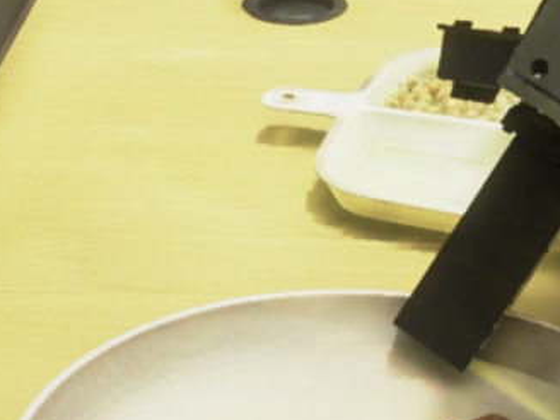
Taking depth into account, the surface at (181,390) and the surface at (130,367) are 2.1 cm apart.
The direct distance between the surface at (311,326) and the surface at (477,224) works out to 6.8 cm.
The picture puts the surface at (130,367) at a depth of 50.4 cm.
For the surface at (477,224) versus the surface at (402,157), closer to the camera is the surface at (477,224).
